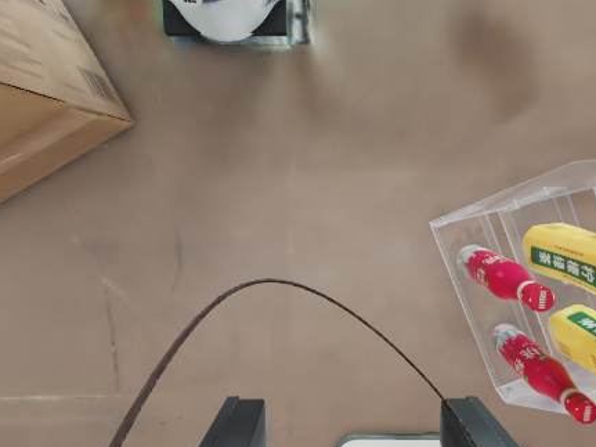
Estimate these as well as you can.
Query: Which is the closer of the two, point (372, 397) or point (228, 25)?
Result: point (228, 25)
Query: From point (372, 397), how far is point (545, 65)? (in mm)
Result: roughly 579 mm
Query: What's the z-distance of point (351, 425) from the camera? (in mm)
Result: roughly 578 mm
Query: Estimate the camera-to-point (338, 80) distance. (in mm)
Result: roughly 515 mm
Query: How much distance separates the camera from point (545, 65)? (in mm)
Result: roughly 481 mm
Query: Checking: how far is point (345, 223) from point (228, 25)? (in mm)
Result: roughly 314 mm
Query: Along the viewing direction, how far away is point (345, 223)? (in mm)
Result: roughly 539 mm
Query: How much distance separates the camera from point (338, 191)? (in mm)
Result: roughly 534 mm
